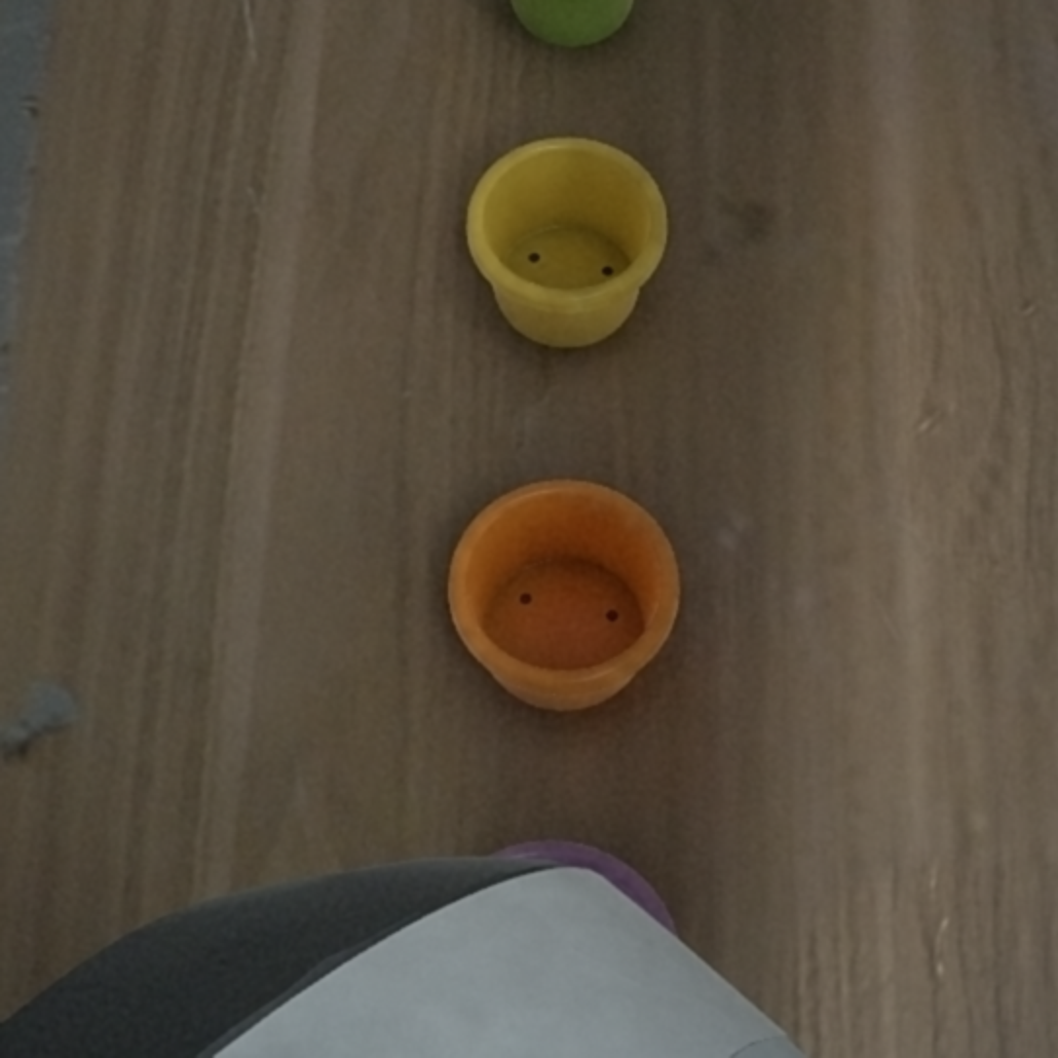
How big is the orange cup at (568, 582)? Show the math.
True span ≈ 5.6 cm
Opposite edges: (485, 666), (642, 508)
Apparent span = √((642 - 485)² + (666 - 508)²) = 223 px
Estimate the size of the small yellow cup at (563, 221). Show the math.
True span ≈ 5.4 cm
Opposite edges: (523, 146), (620, 325)
Apparent span = √((620 - 523)² + (325 - 146)²) = 204 px
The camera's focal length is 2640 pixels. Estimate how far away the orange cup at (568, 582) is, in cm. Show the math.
Distance from the camera = focal length × true span / apparent span = 2640 × 5.6 / 223 = 66.3 cm
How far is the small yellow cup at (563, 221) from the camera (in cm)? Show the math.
Distance from the camera = focal length × true span / apparent span = 2640 × 5.4 / 204 = 69.9 cm
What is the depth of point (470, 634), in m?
0.633
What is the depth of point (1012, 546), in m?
0.685
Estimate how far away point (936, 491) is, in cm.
69.2
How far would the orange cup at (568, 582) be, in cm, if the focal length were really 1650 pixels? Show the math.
Distance from the camera = focal length × true span / apparent span = 1650 × 5.6 / 223 = 41.4 cm
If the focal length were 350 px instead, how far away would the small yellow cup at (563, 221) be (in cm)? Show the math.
Distance from the camera = focal length × true span / apparent span = 350 × 5.4 / 204 = 9.3 cm
